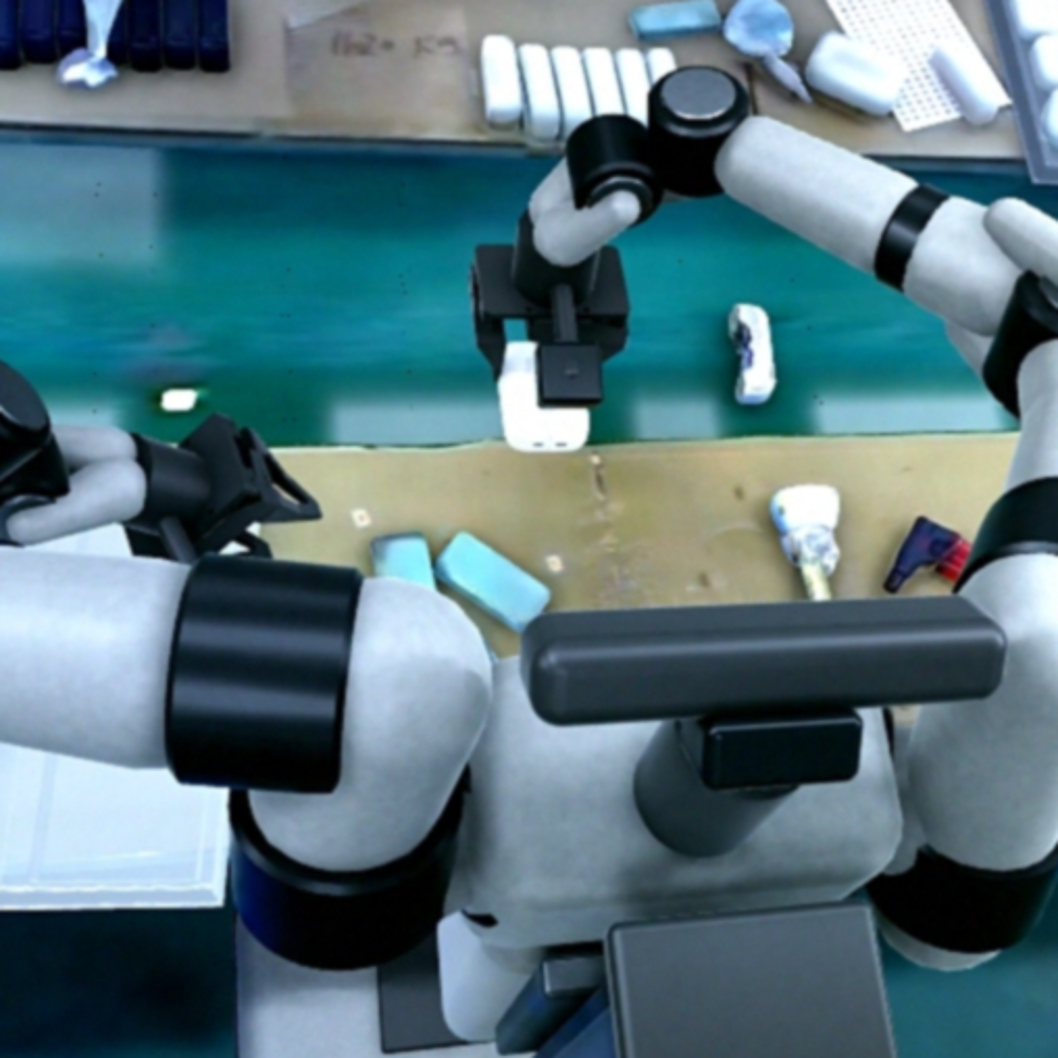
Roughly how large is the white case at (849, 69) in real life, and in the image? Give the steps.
Real size: about 9.0 cm
Opposite edges: (812, 53), (899, 92)
Apparent size = sqrt((899 - 812)^2 + (92 - 53)^2) = 95 px
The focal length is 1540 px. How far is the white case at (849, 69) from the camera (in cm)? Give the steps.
Depth = focal length * real size / apparent size = 1540 * 9.0 / 95 = 145.9 cm
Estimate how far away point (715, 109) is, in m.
0.939
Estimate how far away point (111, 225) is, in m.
1.272
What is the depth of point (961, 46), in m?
1.490
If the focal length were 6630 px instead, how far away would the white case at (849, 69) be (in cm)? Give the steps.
Depth = focal length * real size / apparent size = 6630 * 9.0 / 95 = 628.1 cm
